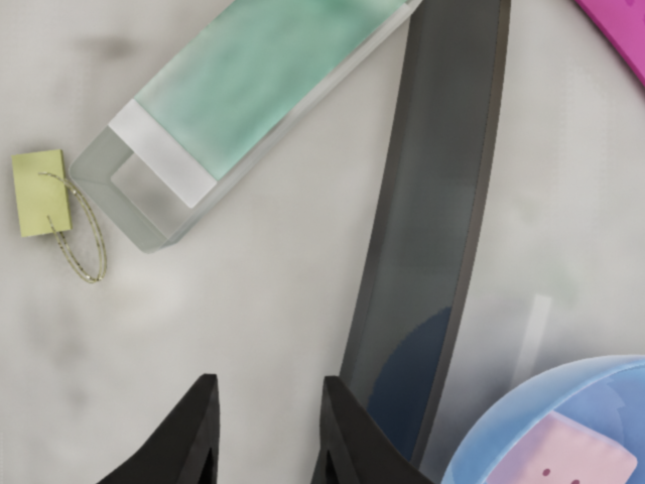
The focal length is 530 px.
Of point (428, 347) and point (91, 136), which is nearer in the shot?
point (91, 136)

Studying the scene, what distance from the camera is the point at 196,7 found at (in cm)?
20.5

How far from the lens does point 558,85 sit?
22.4cm

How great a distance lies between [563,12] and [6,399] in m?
0.32

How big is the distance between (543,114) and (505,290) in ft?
0.27

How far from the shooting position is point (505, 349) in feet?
0.75

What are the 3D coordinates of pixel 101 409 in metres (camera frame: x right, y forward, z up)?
(-0.096, 0.210, -0.075)

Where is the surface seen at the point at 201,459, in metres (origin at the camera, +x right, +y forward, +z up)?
(-0.019, 0.078, -0.035)

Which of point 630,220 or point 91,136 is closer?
point 91,136

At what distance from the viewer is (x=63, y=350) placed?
207 millimetres

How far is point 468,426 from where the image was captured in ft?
0.75

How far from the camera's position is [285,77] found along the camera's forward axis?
16.2 centimetres

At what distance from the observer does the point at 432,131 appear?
21.9cm

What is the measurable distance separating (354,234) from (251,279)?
4.6 cm

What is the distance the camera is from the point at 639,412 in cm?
21.8

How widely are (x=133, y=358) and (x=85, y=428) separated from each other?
4.3 cm
